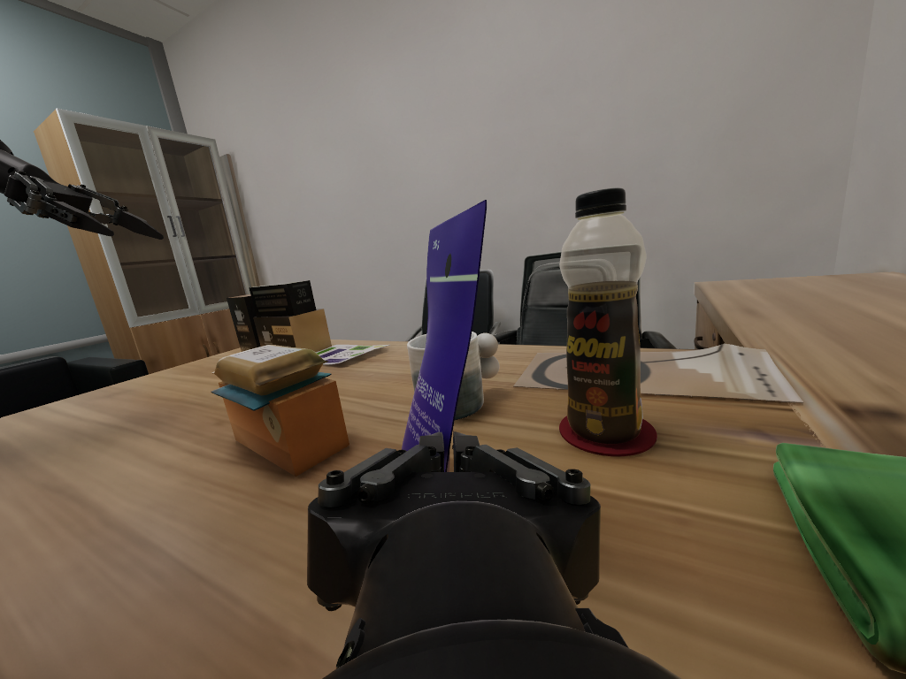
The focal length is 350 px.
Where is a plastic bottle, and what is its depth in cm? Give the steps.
Pixel: (608, 388)
Edge pixels: (602, 205), (602, 443)
Size in the image = 443 - 205 = 238 px
Actual size ≈ 21.4 cm
Depth = focal length × actual size / size in the image = 350 × 21.4 / 238 = 31.5 cm
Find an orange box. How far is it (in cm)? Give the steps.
Pixel: (298, 444)
Edge pixels: (281, 396), (297, 475)
Size in the image = √((297 - 281)² + (475 - 396)²) = 81 px
Actual size ≈ 8.2 cm
Depth = focal length × actual size / size in the image = 350 × 8.2 / 81 = 35.4 cm
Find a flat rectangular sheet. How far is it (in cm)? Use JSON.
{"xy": [682, 375], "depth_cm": 46.4}
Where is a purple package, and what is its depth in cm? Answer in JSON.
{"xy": [444, 257], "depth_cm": 25.4}
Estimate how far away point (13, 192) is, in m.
0.403
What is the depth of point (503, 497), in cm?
11.5
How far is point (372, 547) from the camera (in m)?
0.088
